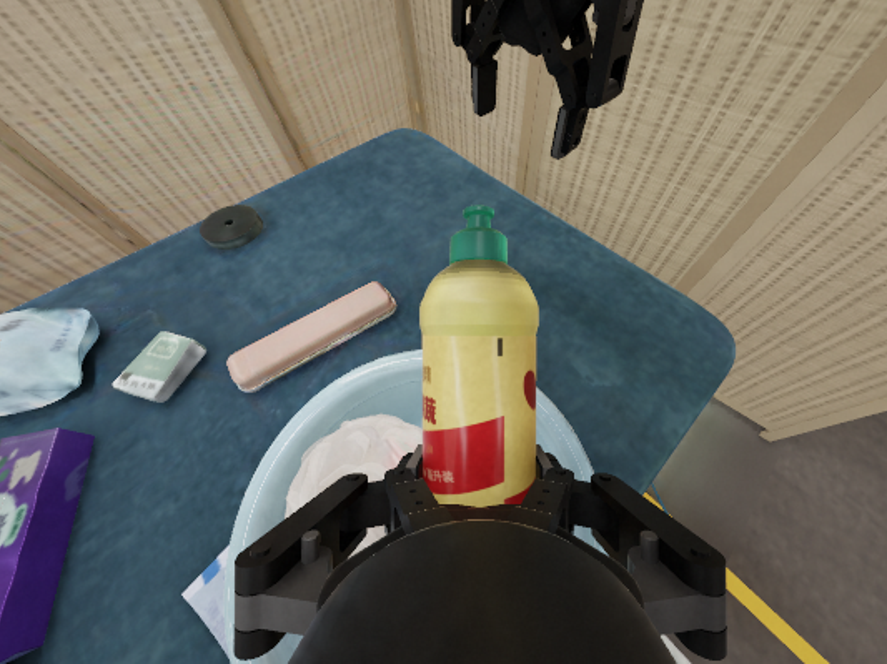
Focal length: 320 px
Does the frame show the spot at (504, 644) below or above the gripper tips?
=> Below
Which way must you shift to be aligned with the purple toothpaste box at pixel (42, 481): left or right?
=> Left
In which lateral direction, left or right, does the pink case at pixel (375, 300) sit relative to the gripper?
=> Left
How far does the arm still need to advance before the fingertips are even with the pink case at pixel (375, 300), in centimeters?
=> ~21.3 cm
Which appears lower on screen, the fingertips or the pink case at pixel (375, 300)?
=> The fingertips
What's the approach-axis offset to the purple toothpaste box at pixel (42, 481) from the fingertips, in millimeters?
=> ~103 mm
